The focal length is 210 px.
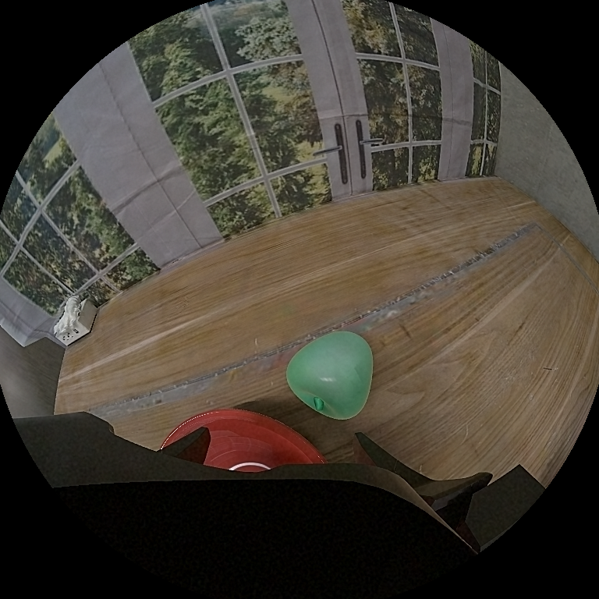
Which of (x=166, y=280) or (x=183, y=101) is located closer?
(x=183, y=101)

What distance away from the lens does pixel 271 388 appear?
0.205 meters

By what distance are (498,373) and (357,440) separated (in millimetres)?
199

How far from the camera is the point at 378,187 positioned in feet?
1.361

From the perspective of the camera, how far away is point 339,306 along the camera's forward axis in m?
0.251

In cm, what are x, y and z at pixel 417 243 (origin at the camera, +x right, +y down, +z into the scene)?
(18.5, -8.7, 29.3)

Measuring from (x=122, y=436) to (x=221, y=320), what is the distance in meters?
0.232

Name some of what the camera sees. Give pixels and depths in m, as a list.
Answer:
- green apple (343, 388): 0.132 m
- crumpled tissue (70, 305): 0.287 m
- white box (86, 320): 0.312 m

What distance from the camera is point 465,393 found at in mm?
157

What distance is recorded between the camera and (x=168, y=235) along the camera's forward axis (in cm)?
33.7

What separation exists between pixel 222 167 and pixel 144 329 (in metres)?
0.296

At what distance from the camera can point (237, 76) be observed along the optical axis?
181mm

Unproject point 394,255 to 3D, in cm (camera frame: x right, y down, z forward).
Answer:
(13.7, -6.4, 28.6)

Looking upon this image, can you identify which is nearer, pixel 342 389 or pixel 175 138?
pixel 342 389

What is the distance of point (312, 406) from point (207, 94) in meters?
0.416

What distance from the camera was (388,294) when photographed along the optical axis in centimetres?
24.8

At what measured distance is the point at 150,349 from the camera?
261 mm

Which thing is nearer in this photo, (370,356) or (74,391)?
(370,356)
